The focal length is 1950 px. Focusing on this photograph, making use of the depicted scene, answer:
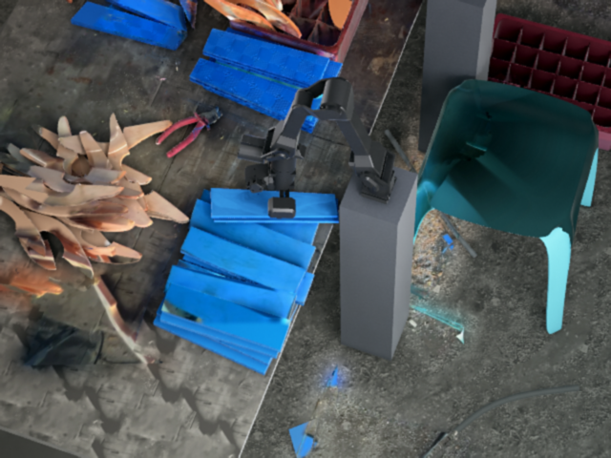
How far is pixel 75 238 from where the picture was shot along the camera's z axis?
4.487 metres

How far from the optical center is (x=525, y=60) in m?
5.448

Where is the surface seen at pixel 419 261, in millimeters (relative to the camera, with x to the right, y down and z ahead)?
(306, 88, 5215)

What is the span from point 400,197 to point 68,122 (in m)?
0.830

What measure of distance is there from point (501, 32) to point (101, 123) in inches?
53.42

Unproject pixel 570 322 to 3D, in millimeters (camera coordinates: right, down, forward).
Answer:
(697, 247, 5120)

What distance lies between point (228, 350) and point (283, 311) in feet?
0.495

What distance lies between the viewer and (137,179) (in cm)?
457.4

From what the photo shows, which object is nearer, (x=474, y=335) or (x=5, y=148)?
(x=5, y=148)

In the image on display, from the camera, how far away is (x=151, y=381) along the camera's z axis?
171.99 inches

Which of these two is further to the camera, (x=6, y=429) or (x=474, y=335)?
(x=474, y=335)

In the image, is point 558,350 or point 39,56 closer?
point 39,56

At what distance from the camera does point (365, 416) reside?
5018mm

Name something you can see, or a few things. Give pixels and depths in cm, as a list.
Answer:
- blue strip (236, 316): 436.9 cm
- green plastic chair (482, 132): 481.7 cm
- textured blue rubber sheet (230, 82): 461.0 cm

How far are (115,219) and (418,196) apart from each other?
789 mm

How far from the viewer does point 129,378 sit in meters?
4.373

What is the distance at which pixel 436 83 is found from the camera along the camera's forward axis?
502.7 centimetres

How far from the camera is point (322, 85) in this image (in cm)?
414.4
